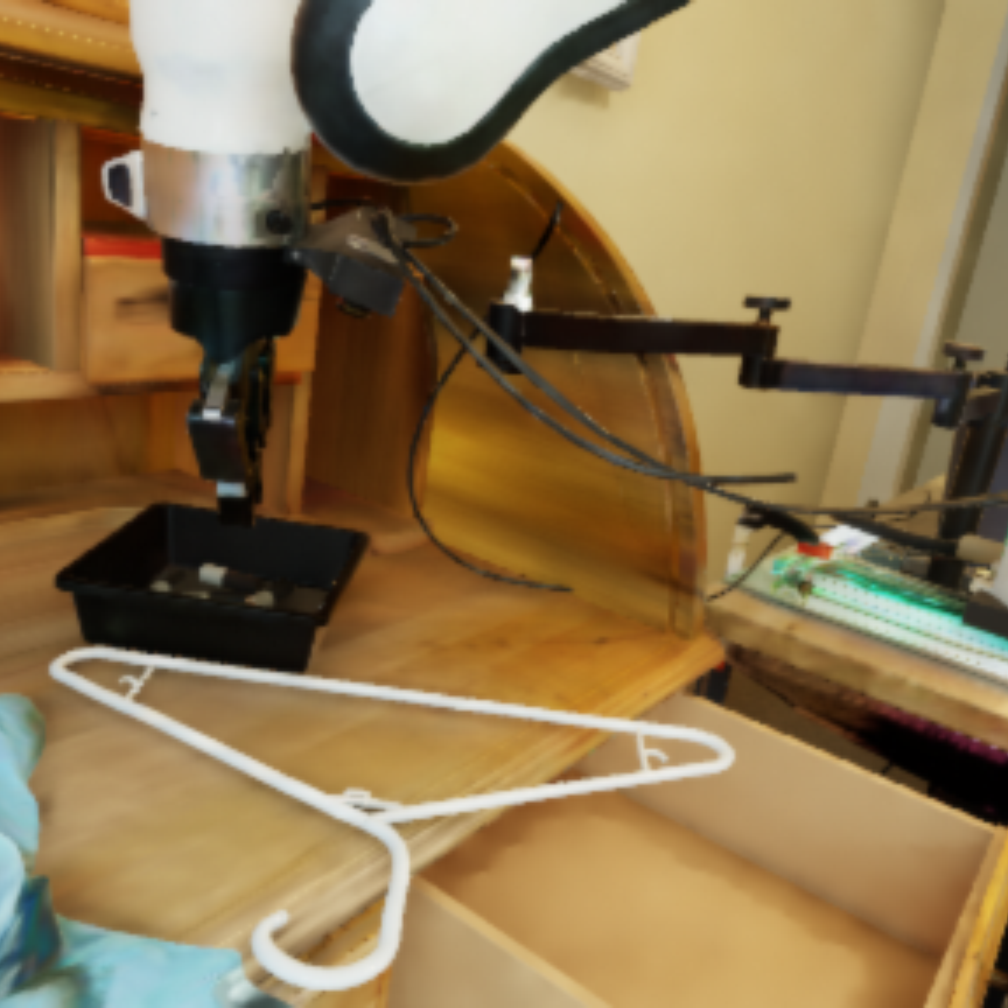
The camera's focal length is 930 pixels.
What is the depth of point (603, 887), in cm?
69.1
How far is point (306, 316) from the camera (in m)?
0.765
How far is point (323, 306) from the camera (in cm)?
91.4
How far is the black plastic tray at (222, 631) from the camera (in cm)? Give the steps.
Real span: about 17.8 cm
Edge pixels: (67, 563), (338, 604)
Apparent span = sqrt((338 - 67)^2 + (604 - 563)^2) = 274 px
Distance = focal length * real span / apparent span = 930 * 17.8 / 274 = 60.4 cm
